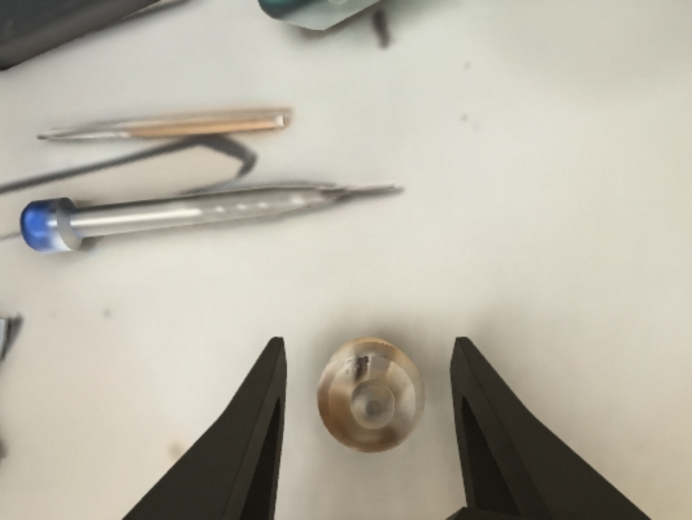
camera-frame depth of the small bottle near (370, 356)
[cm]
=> 12.6 cm
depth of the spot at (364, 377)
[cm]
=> 12.3 cm
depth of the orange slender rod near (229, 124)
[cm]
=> 17.2 cm
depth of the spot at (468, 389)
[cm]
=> 11.9 cm
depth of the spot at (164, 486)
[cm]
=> 8.2 cm
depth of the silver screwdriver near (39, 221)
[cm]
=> 15.7 cm
